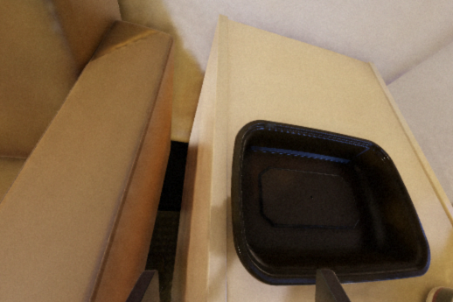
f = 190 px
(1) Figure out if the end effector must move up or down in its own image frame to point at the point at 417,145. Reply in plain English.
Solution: Aiming the end effector at the point at 417,145 requires, in the camera image, a move up.
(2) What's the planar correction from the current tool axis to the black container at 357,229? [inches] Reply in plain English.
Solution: The in-plane displacement from the gripper axis to the black container at 357,229 amounts to 5.8 inches to the right and 2.5 inches down.
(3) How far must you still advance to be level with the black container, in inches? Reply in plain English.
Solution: Measured along the approach axis, the fingertips are short of the black container by 4.9 inches.
